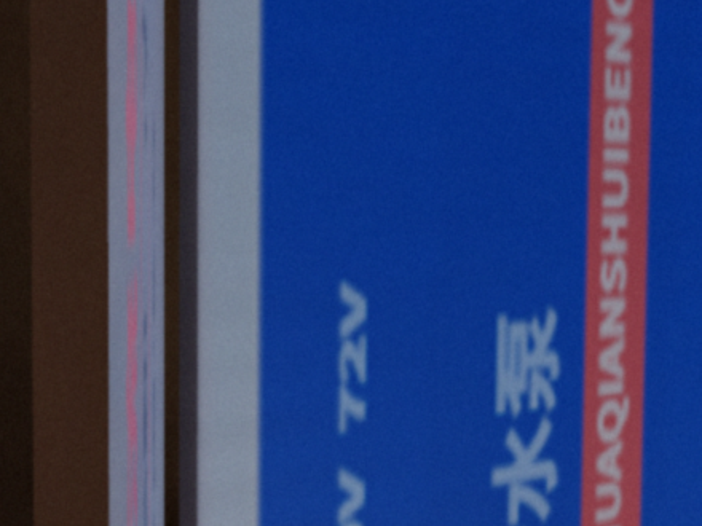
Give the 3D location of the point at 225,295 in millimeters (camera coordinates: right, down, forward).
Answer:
(-15, 4, 183)

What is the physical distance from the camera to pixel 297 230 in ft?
0.625

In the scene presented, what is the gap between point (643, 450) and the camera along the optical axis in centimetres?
24.2

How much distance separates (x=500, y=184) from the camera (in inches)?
8.52

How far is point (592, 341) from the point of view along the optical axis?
23.2 centimetres

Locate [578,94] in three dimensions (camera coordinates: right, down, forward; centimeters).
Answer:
(3.3, -2.5, 22.7)

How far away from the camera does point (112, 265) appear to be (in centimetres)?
7.4

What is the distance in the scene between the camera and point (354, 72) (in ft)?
0.644

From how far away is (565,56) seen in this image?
225 mm

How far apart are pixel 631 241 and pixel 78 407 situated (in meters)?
0.176

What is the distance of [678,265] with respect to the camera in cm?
24.6

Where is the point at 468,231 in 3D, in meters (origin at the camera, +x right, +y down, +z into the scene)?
(0.016, -0.004, 0.212)

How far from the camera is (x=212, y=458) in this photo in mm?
182
